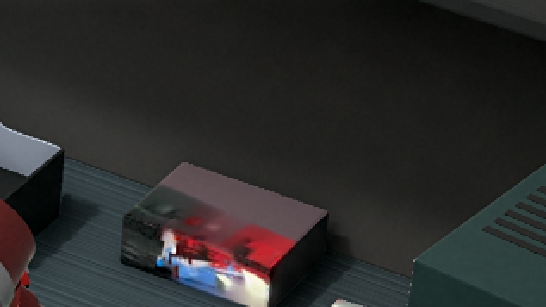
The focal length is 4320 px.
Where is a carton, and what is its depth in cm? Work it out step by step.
Position in the image: (181, 228)
Opposite edges: (134, 206), (313, 268)
Size in pixels = √((313 − 134)² + (268 − 206)²) = 189 px
Real size ≈ 14.6 cm
Distance = focal length × real size ÷ size in pixels = 4320 × 14.6 ÷ 189 = 333.7 cm
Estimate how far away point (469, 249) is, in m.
2.841
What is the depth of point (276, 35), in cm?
331.4
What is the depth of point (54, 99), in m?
3.451
